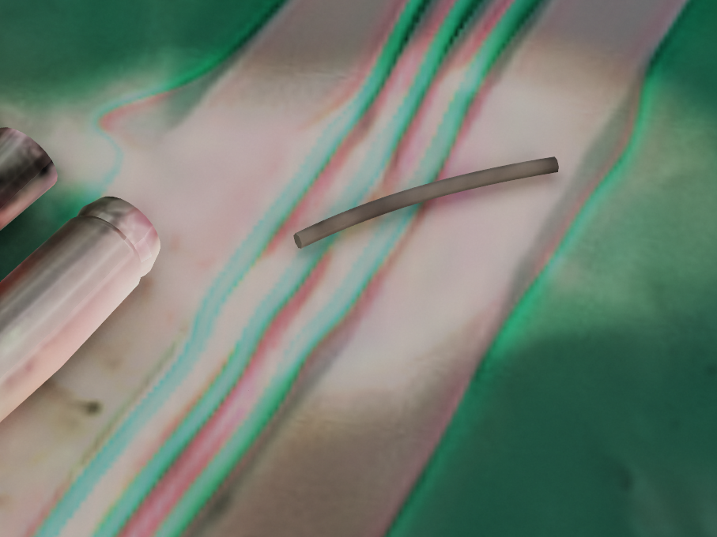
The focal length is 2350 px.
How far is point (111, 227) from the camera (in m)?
0.49
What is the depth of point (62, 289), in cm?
48.3
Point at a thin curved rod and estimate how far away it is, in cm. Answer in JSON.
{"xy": [312, 233], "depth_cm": 51.9}
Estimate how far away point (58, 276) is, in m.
0.48
